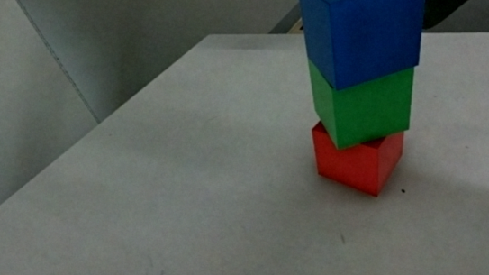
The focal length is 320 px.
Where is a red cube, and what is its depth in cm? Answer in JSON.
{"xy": [349, 162], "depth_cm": 23.4}
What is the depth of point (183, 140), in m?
0.352
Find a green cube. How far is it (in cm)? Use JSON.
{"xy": [352, 111], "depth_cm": 19.9}
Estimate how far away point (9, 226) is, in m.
0.309
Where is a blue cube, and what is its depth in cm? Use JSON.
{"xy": [377, 10], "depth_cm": 16.0}
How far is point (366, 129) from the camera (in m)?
0.209
